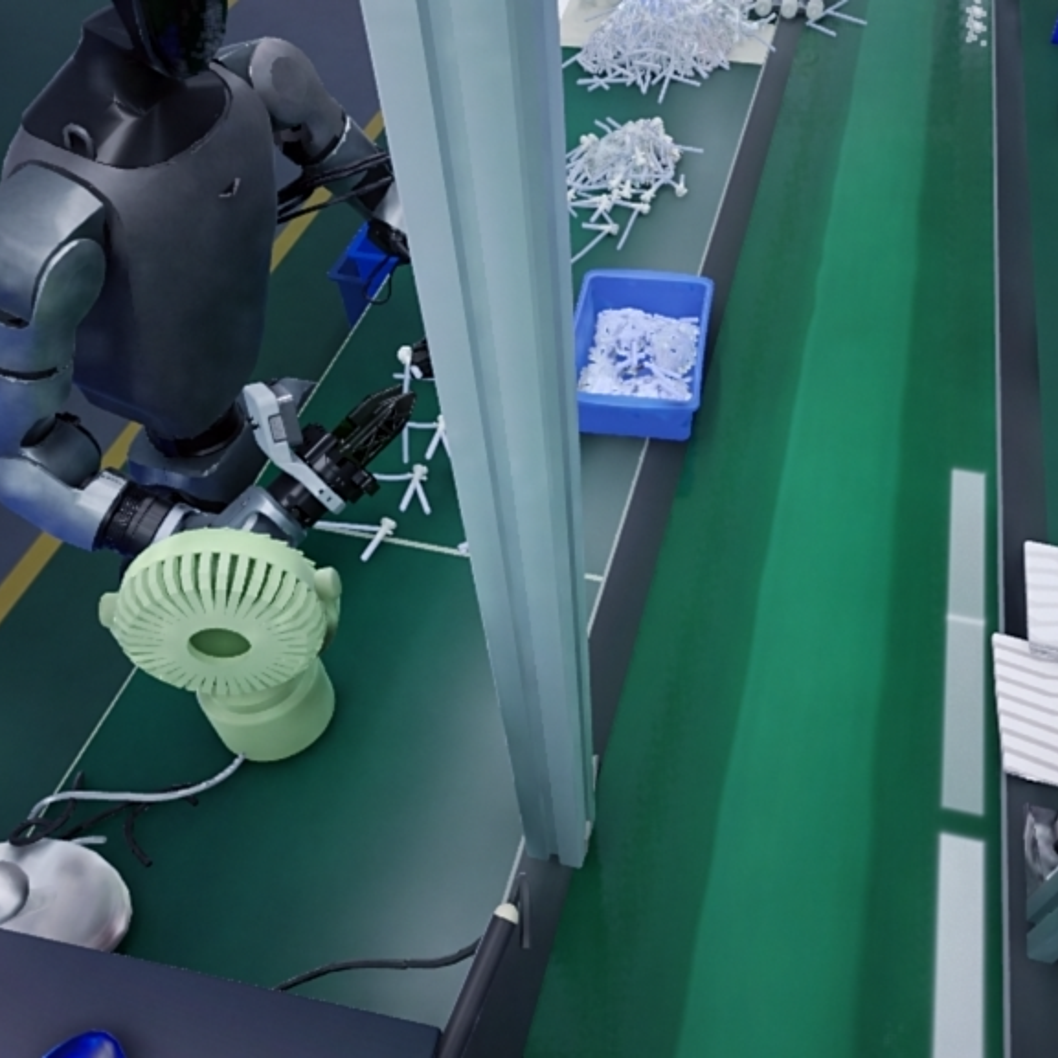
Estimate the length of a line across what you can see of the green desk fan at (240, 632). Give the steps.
Real size ≈ 12.7 cm
Endpoints: (188, 690), (306, 560)
Apparent size = sqrt((306 - 188)^2 + (690 - 560)^2) = 176 px
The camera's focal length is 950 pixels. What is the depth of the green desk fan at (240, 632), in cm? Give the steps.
Depth = focal length * real size / apparent size = 950 * 12.7 / 176 = 68.6 cm
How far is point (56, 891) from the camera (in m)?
0.642
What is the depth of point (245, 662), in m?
0.651
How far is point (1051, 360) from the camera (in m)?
1.028
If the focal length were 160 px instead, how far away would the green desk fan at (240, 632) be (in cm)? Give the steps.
Depth = focal length * real size / apparent size = 160 * 12.7 / 176 = 11.5 cm
